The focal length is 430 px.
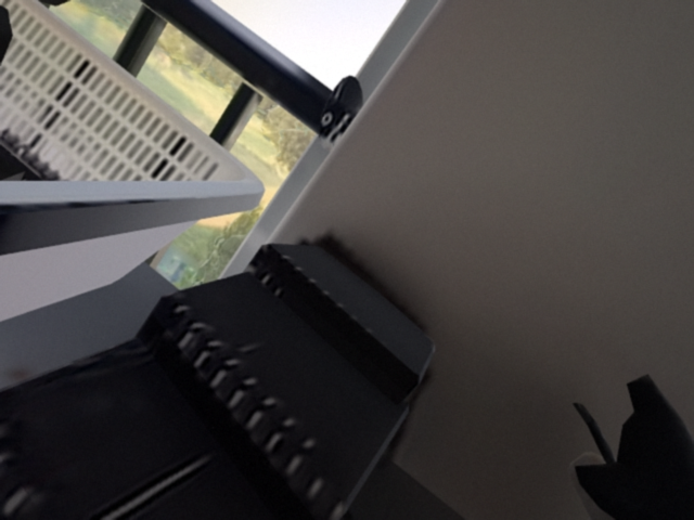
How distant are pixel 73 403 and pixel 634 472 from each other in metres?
0.268

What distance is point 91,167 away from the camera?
35.1 centimetres

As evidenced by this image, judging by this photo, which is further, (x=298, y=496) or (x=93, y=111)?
(x=93, y=111)

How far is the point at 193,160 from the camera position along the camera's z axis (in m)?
0.352

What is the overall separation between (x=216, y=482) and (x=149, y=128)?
0.291 meters

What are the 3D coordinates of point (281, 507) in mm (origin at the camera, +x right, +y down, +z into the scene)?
(-26, 98, 171)

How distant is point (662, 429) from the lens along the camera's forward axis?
0.242 meters

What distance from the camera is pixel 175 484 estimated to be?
0.513ft

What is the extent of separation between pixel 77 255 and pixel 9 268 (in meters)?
0.040

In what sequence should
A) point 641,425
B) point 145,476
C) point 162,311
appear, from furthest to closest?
1. point 641,425
2. point 162,311
3. point 145,476

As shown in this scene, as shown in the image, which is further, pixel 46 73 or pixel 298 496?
pixel 46 73

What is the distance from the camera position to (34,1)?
1.188 feet

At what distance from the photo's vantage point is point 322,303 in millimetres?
269

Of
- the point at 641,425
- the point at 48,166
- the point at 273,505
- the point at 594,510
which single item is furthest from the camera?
the point at 48,166

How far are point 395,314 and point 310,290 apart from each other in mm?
89

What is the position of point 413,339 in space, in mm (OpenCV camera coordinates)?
(48, 57, 311)

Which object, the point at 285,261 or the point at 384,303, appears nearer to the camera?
the point at 285,261

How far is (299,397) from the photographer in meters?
0.203

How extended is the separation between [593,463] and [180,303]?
11.69 inches

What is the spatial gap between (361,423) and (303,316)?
0.263ft

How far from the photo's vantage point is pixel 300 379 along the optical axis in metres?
0.216

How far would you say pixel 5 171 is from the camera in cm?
29.9

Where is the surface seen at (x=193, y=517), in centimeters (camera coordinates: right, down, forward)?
(-5.4, 9.0, 15.1)
